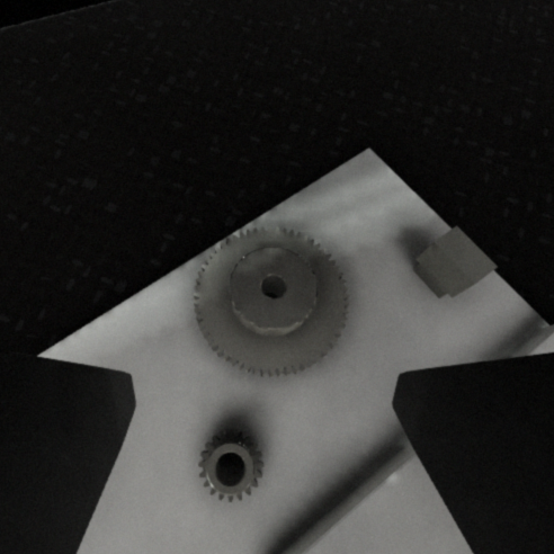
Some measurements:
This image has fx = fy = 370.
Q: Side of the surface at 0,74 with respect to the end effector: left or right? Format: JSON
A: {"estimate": "left"}
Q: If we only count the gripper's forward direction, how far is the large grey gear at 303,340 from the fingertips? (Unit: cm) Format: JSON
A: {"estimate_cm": 4.0}
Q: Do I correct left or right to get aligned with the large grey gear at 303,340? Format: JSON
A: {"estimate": "right"}
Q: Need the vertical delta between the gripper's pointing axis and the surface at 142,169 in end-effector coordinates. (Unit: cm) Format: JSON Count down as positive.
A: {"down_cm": -4.0}
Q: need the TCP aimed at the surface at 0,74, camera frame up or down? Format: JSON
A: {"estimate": "up"}
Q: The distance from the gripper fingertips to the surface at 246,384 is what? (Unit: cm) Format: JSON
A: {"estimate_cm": 4.6}
